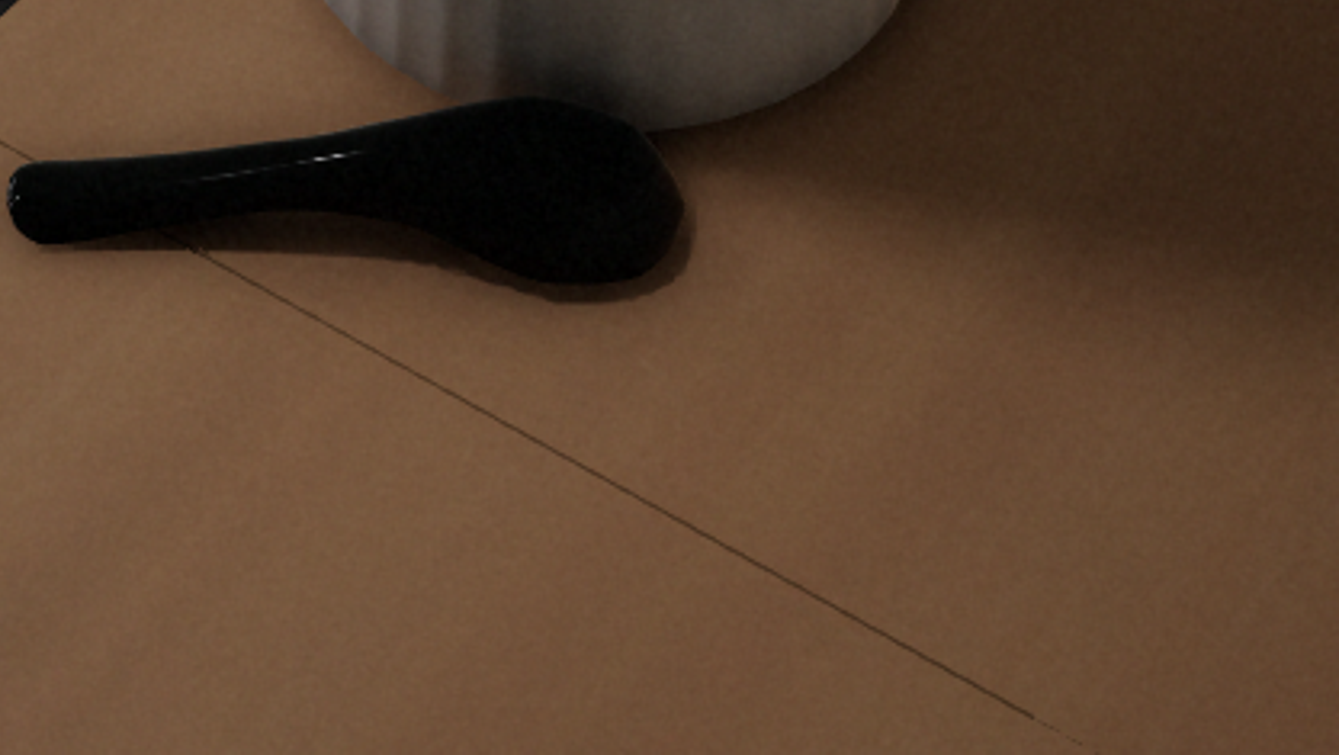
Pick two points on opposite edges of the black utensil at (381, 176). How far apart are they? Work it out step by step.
Real size ≈ 12.2 cm
Edge pixels: (135, 157), (683, 200)
Size in the image = √((683 - 135)² + (200 - 157)²) = 550 px
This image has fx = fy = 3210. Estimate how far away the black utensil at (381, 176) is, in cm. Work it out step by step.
Depth = focal length × real size / size in the image = 3210 × 12.2 / 550 = 71.2 cm
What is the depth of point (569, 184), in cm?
69.8
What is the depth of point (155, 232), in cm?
72.0
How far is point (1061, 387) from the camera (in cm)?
68.6
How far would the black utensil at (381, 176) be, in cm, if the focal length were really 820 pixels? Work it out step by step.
Depth = focal length × real size / size in the image = 820 × 12.2 / 550 = 18.2 cm
